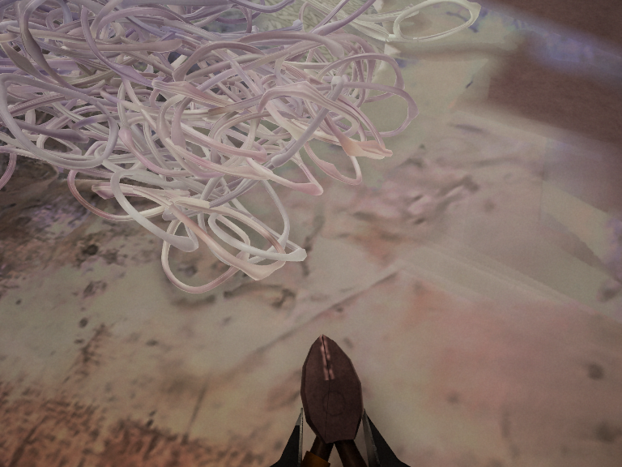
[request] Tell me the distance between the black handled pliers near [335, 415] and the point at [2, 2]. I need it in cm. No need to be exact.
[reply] 27 centimetres
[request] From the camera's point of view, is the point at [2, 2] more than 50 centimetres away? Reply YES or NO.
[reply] NO
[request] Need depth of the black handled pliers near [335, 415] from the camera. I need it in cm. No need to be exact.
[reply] 13 centimetres
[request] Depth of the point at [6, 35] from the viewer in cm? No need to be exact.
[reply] 19 centimetres
